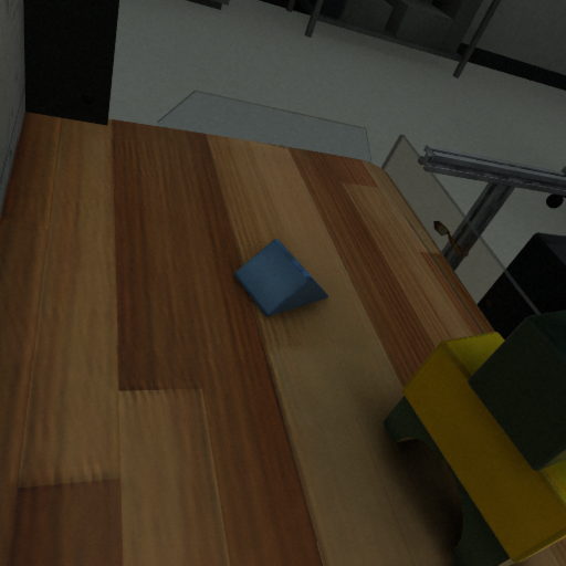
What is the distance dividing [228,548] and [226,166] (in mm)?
222

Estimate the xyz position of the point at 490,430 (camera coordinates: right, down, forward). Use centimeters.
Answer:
(6.0, 4.3, 14.4)

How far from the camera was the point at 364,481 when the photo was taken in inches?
7.02

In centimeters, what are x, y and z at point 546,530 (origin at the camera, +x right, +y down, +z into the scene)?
(6.9, 6.5, 13.1)

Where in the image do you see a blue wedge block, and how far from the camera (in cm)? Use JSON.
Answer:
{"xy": [265, 274], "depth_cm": 22.9}

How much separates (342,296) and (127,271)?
104mm

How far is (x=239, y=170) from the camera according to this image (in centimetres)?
31.0

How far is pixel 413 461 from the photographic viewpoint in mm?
192

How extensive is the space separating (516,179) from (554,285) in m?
0.12

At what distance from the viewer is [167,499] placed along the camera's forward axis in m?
0.15

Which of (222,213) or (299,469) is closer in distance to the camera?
(299,469)

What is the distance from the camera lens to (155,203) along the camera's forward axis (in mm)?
258

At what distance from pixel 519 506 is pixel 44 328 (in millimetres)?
165

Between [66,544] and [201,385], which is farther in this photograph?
[201,385]

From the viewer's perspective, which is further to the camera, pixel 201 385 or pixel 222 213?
pixel 222 213

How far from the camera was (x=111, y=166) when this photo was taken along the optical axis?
0.27m

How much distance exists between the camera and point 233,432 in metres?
0.18

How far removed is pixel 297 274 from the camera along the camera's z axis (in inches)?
8.83
